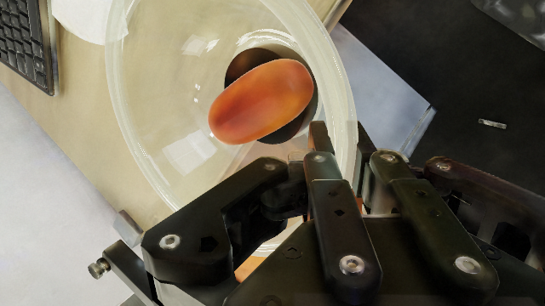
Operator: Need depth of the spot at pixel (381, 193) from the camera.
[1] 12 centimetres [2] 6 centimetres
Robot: 1
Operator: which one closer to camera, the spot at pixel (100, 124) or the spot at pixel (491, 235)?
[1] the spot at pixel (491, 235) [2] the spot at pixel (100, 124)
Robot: 1
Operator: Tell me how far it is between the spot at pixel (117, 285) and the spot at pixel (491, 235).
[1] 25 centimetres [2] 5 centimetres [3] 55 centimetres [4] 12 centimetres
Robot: 3
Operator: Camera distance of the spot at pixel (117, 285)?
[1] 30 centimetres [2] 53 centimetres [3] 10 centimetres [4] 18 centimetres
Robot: 2
